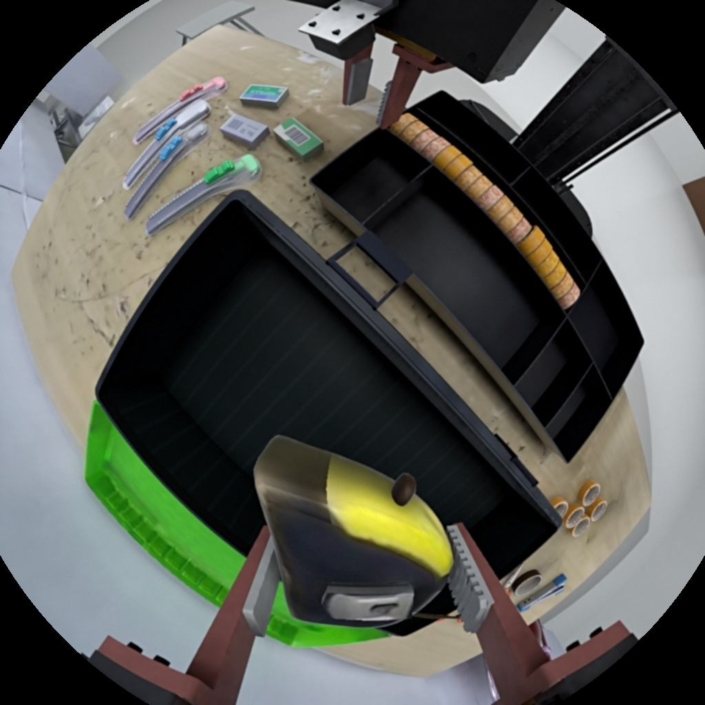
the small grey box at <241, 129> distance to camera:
21 cm
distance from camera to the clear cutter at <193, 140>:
21 cm
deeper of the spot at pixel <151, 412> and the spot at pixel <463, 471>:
The spot at pixel <463, 471>
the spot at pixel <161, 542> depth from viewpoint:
24 cm
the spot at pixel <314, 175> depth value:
19 cm
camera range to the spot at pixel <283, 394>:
24 cm
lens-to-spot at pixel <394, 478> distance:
24 cm
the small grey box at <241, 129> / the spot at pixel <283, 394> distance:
27 cm
